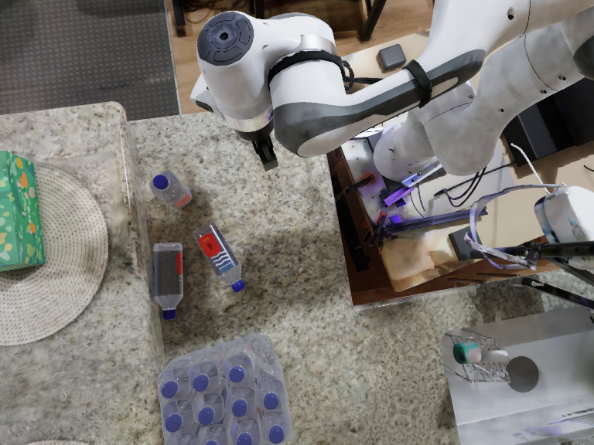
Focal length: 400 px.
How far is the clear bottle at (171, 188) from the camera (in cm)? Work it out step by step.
Actual size ≈ 6.5 cm
Opposite edges: (160, 201), (180, 180)
Size in the image = √((180 − 160)² + (201 − 180)²) = 29 px
Distance = focal length × actual size / size in the image = 400 × 6.5 / 29 = 89.7 cm
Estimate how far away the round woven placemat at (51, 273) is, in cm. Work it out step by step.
Actual size ≈ 35.3 cm
Opposite edges: (34, 341), (77, 179)
Size in the image = √((77 − 34)² + (341 − 179)²) = 168 px
Distance = focal length × actual size / size in the image = 400 × 35.3 / 168 = 84.0 cm
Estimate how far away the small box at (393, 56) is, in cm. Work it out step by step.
Actual size ≈ 7.3 cm
Opposite edges: (379, 61), (403, 53)
Size in the image = √((403 − 379)² + (61 − 53)²) = 25 px
Distance = focal length × actual size / size in the image = 400 × 7.3 / 25 = 116.8 cm
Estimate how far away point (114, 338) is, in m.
0.849
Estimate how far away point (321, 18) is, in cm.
200.7
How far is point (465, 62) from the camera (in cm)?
44.1
